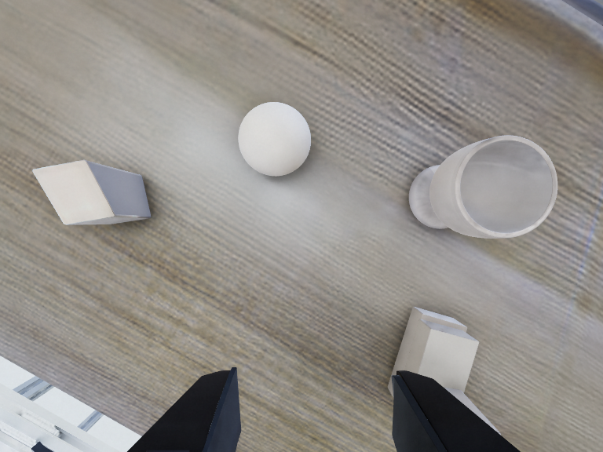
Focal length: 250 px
[request] What's the depth to the flat block @ (x=426, y=359)? Tell me briefly.
[reply] About 6 inches.
[request] What's the length of the vector from point (x=209, y=194) to the cup @ (x=519, y=169)? Tell me briefly.
[reply] My estimate is 7 inches.
[request] Depth of the ball @ (x=275, y=135) from the viewer? Tell me briefly.
[reply] Looks like 5 inches.
[request] If you measured from the camera, would point (x=476, y=34) or point (x=527, y=181) be closer? Tell me briefly.
[reply] Point (x=527, y=181), I think.
[request] Please tell me whether the cup @ (x=519, y=169) or point (x=74, y=278) is farther from the camera. Tell me briefly.
[reply] Point (x=74, y=278) is the farther one.
